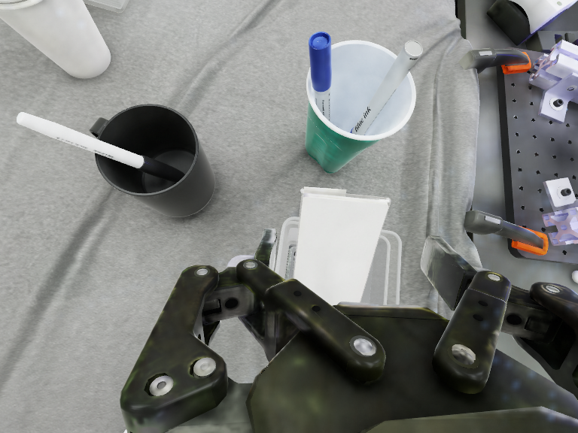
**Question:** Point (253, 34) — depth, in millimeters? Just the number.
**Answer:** 382

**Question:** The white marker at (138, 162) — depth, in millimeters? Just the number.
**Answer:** 246

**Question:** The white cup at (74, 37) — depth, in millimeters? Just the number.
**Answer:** 293

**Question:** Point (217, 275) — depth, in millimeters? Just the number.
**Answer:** 109

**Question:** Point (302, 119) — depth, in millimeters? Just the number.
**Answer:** 362

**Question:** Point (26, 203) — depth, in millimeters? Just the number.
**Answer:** 309

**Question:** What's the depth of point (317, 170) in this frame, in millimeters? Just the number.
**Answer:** 343

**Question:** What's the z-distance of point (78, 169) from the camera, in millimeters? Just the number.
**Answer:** 323

